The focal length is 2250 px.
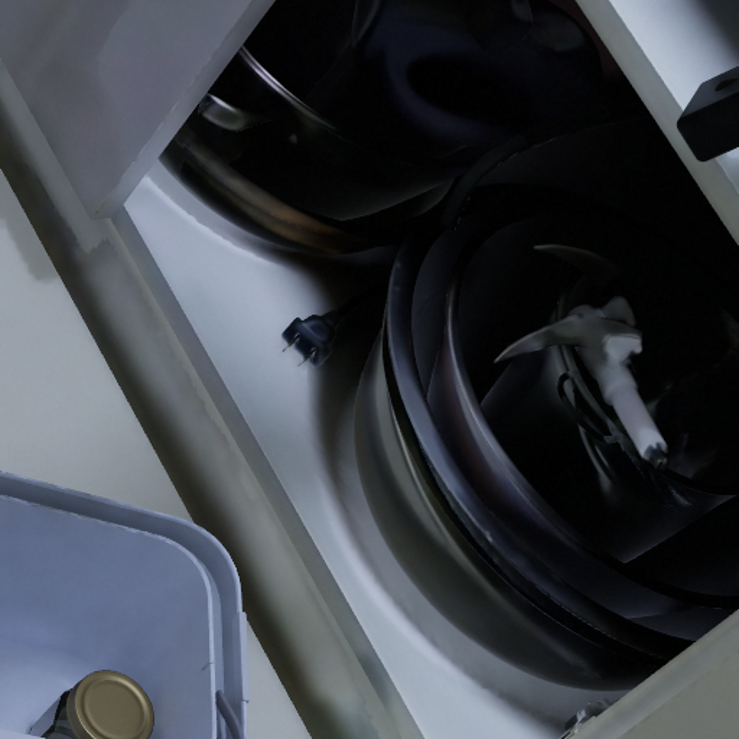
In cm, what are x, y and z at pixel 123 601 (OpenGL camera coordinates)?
(-13.3, -12.5, -121.2)

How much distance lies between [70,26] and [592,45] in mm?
339

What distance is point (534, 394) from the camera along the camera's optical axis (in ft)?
4.107

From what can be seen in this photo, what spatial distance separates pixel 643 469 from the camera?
1216 mm

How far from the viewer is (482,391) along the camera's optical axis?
1.407m

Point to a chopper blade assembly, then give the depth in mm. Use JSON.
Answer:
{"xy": [605, 355], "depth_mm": 1225}

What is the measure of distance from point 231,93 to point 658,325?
11.37 inches

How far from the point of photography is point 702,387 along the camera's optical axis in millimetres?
1342

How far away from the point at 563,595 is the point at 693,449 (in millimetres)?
191

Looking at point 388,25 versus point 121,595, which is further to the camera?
point 388,25

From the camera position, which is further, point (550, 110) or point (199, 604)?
point (550, 110)

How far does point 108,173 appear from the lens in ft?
4.342

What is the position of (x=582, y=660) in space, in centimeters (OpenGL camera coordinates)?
(11.9, -16.2, -125.5)

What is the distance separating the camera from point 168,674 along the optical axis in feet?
3.900

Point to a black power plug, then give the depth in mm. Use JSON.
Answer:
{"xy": [302, 339], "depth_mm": 1349}

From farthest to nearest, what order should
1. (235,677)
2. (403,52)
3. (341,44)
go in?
(341,44) → (403,52) → (235,677)

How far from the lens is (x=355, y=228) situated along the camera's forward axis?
1.374m

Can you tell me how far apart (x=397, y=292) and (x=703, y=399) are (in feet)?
0.685

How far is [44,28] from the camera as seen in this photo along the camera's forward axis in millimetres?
1345
